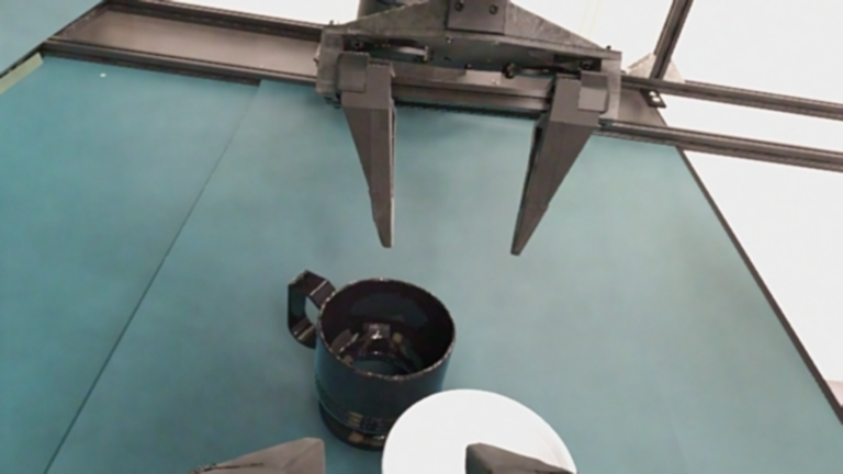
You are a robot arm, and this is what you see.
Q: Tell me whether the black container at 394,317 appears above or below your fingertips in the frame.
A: The black container at 394,317 appears above the fingertips in the frame.
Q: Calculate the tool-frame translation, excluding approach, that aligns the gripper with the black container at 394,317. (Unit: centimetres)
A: It's 1 cm to the left and 8 cm down.
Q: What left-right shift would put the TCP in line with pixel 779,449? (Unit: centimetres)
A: Estimate: 23 cm to the right.
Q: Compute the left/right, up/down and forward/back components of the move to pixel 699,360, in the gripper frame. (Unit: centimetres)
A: The hand-frame displacement from the fingertips to pixel 699,360 is 20 cm to the right, 13 cm down and 30 cm forward.
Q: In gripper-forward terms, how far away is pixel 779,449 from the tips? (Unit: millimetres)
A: 239 mm forward.
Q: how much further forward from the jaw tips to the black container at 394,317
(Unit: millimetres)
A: Around 249 mm to go.
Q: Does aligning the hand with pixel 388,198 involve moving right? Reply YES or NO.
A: NO
